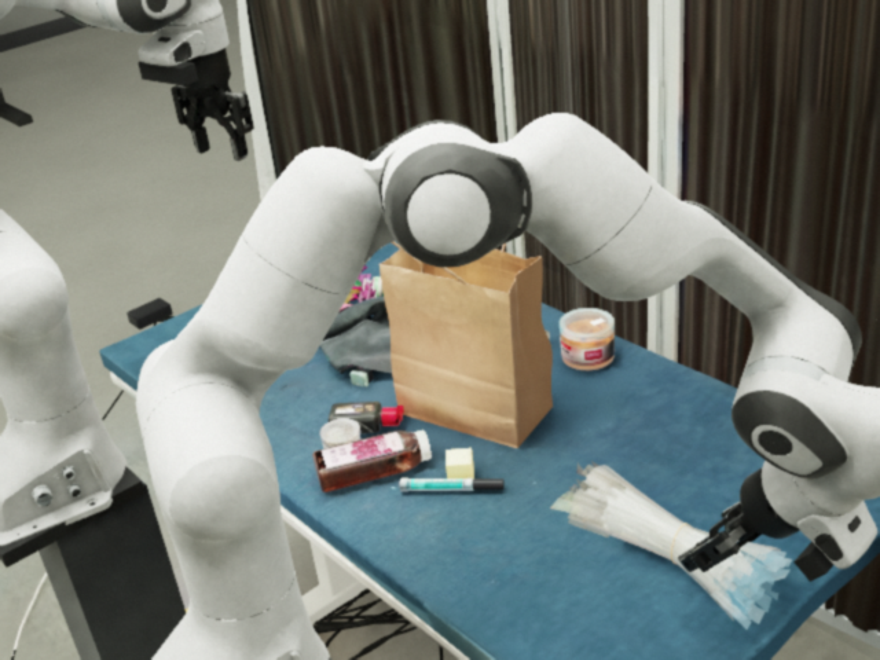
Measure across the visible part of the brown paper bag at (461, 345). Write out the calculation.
Physical size ≈ 22.8 cm
Endpoints: (390, 345), (551, 345)
Apparent size = 551 - 390 = 161 px
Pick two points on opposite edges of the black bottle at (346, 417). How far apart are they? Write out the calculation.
Physical size ≈ 7.6 cm
Endpoints: (328, 417), (381, 417)
Apparent size = 381 - 328 = 53 px
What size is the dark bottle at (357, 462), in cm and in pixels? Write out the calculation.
Physical size ≈ 14.4 cm
Endpoints: (316, 473), (419, 446)
Apparent size = sqrt((419 - 316)^2 + (473 - 446)^2) = 106 px
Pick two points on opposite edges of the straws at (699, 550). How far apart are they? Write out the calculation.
Physical size ≈ 26.4 cm
Endpoints: (583, 480), (778, 598)
Apparent size = sqrt((778 - 583)^2 + (598 - 480)^2) = 228 px
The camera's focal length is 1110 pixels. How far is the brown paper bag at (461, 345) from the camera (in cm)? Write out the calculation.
Distance = focal length * physical size / apparent size = 1110 * 22.8 / 161 = 157.2 cm
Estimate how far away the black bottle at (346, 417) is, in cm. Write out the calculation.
Distance = focal length * physical size / apparent size = 1110 * 7.6 / 53 = 159.2 cm
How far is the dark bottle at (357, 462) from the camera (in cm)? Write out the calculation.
Distance = focal length * physical size / apparent size = 1110 * 14.4 / 106 = 150.8 cm
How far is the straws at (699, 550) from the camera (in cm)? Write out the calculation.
Distance = focal length * physical size / apparent size = 1110 * 26.4 / 228 = 128.5 cm
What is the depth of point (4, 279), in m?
1.29
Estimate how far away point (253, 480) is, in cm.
96.0
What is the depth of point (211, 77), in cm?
160.0
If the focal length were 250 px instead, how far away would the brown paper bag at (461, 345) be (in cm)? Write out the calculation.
Distance = focal length * physical size / apparent size = 250 * 22.8 / 161 = 35.4 cm
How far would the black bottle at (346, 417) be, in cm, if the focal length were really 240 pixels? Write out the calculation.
Distance = focal length * physical size / apparent size = 240 * 7.6 / 53 = 34.4 cm
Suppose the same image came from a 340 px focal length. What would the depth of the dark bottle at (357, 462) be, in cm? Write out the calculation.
Distance = focal length * physical size / apparent size = 340 * 14.4 / 106 = 46.2 cm
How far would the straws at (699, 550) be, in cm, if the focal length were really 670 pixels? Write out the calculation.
Distance = focal length * physical size / apparent size = 670 * 26.4 / 228 = 77.6 cm
